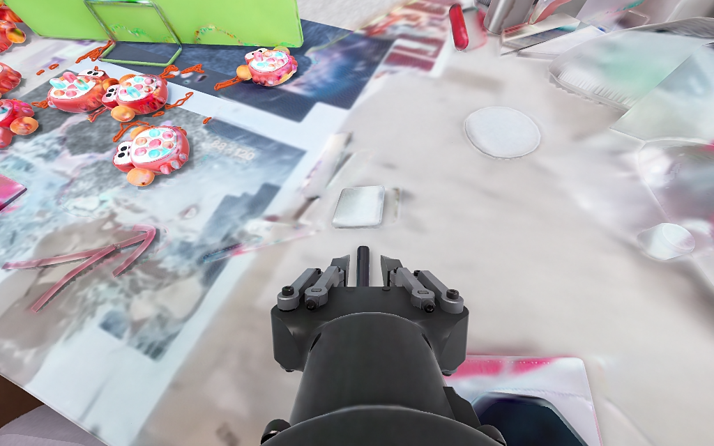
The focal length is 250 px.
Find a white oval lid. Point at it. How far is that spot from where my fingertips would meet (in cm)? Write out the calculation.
Where the fingertips would meet: pixel (365, 258), depth ≈ 23.3 cm
White oval lid: pixel (487, 134), depth ≈ 40.6 cm
Forward = object depth - fingertip depth = 40.6 - 23.3 = 17.3 cm
Right of the fingertips ≈ 20.6 cm
Down from the fingertips ≈ -17.8 cm
Straight-line distance = sqrt(forward^2 + right^2 + down^2) = sqrt(17.3^2 + 20.6^2 + (-17.8)^2) = 32.3 cm
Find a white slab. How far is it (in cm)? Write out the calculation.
Position in the image: (347, 212)
Edges: (336, 207), (383, 205)
Apparent size = sqrt((383 - 336)^2 + (207 - 205)^2) = 47 px
Physical size ≈ 6.3 cm
Depth = focal length * physical size / apparent size = 250 * 6.3 / 47 = 33.5 cm
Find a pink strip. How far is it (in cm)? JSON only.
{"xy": [95, 255], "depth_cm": 30.5}
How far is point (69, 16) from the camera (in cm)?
50.3
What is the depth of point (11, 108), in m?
0.40
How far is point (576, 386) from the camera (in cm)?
23.9
